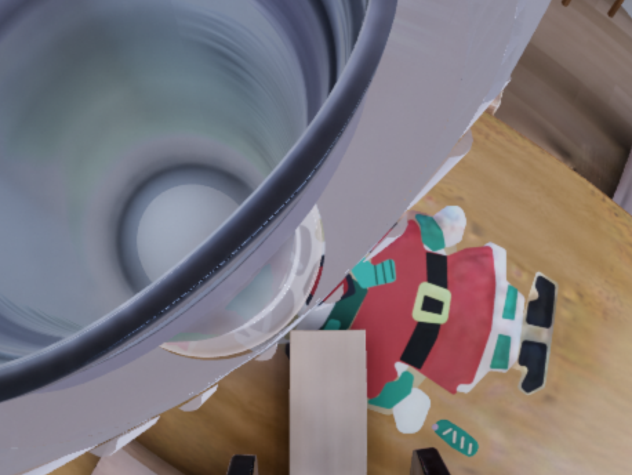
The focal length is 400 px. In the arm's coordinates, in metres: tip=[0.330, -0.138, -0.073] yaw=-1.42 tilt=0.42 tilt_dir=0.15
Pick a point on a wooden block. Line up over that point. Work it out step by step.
Wooden block: pixel (334, 457)
Where the gripper would land: (333, 467)
Gap right in the picture ≈ 0.001 m
Gap up in the picture ≈ 0.004 m
Picture right, in the arm's axes = (cos(yaw), sin(yaw)) = (cos(-1.42), sin(-1.42)) = (0.150, -0.989)
Picture up, in the arm's axes = (-sin(yaw), cos(yaw)) = (0.989, 0.150)
Move = gap right × picture right + gap up × picture up = 0.001 × (0.150, -0.989) + 0.004 × (0.989, 0.150) = (0.004, 0.000) m
New position = tip + move = (0.330, -0.138) + (0.004, 0.000) = (0.334, -0.138) m
Length of the move = √(0.004² + 0.000²) = 0.004 m
Lined up before moving (within 0.02 m)? 0.004 < 0.02, so yes
